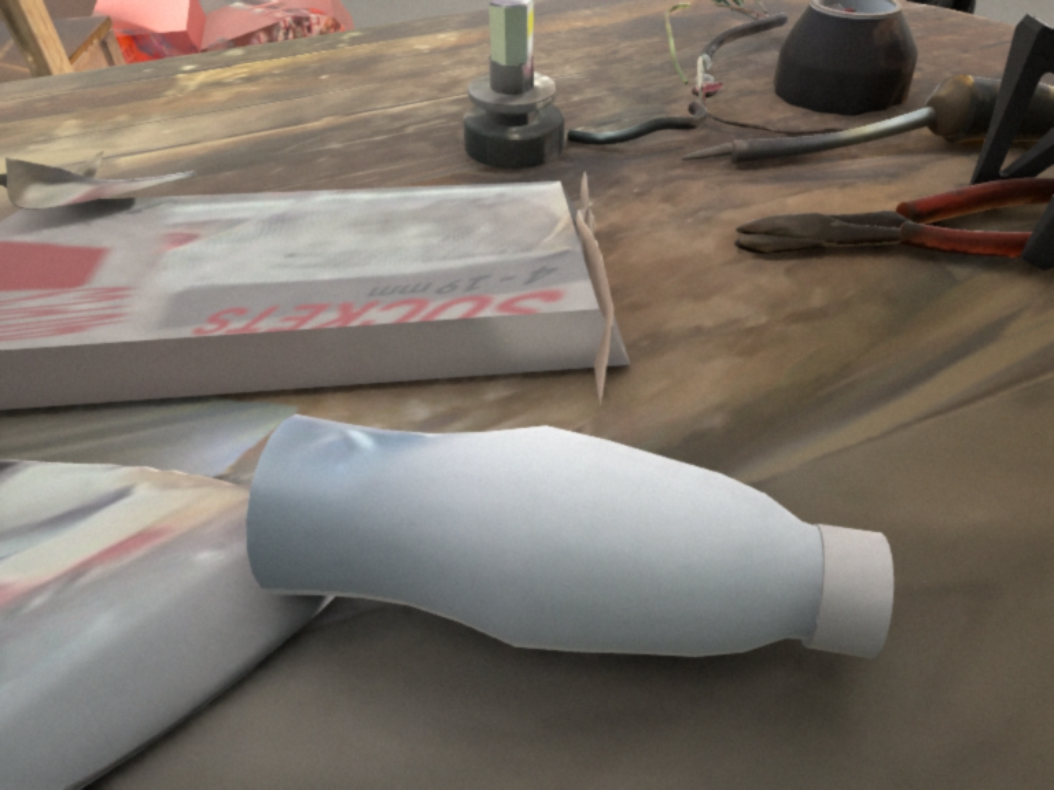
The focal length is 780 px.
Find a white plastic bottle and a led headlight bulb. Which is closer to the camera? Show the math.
White plastic bottle: pixel (522, 578), depth ≈ 17.9 cm
Led headlight bulb: pixel (502, 110), depth ≈ 41.0 cm
Compare the depths: 17.9 < 41.0
Closer: white plastic bottle
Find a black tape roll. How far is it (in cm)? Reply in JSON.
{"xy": [877, 39], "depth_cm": 44.8}
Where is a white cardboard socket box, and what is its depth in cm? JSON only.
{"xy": [384, 309], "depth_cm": 29.8}
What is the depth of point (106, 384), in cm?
29.0
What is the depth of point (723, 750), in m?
0.192
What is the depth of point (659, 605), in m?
0.178
